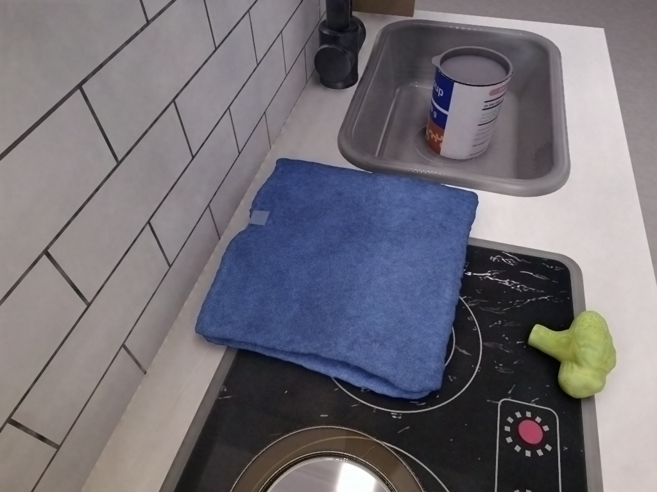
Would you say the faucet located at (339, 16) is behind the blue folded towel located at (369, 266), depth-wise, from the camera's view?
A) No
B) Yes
B)
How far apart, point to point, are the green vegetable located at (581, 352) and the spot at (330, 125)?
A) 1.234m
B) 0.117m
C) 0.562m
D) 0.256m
D)
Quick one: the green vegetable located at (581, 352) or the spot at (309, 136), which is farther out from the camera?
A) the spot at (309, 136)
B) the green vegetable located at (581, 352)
A)
